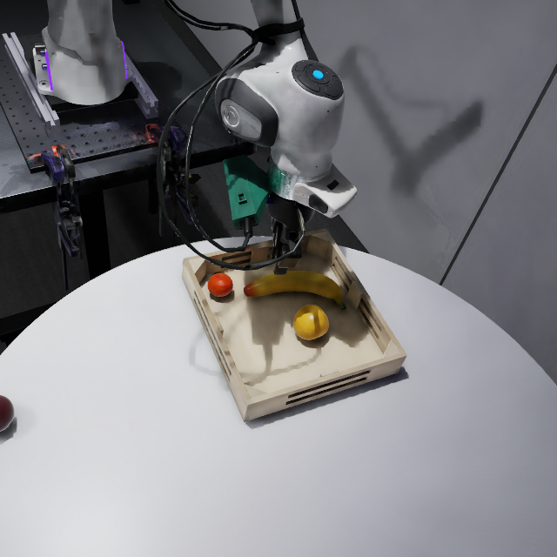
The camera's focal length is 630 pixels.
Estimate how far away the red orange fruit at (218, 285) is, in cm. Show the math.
Physical size ≈ 4.2 cm
Opposite edges: (208, 285), (233, 285)
Apparent size = 233 − 208 = 25 px
Depth = focal length × physical size / apparent size = 630 × 4.2 / 25 = 105.8 cm
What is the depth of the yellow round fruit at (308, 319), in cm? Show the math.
Physical size ≈ 5.6 cm
Opposite edges: (302, 307), (318, 337)
Apparent size = √((318 − 302)² + (337 − 307)²) = 34 px
Depth = focal length × physical size / apparent size = 630 × 5.6 / 34 = 103.8 cm
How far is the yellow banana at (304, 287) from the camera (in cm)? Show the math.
Physical size ≈ 15.7 cm
Opposite edges: (253, 280), (340, 292)
Apparent size = √((340 − 253)² + (292 − 280)²) = 88 px
Depth = focal length × physical size / apparent size = 630 × 15.7 / 88 = 112.4 cm
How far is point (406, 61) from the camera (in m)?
1.827
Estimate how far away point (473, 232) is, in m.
1.790
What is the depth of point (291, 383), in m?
1.011
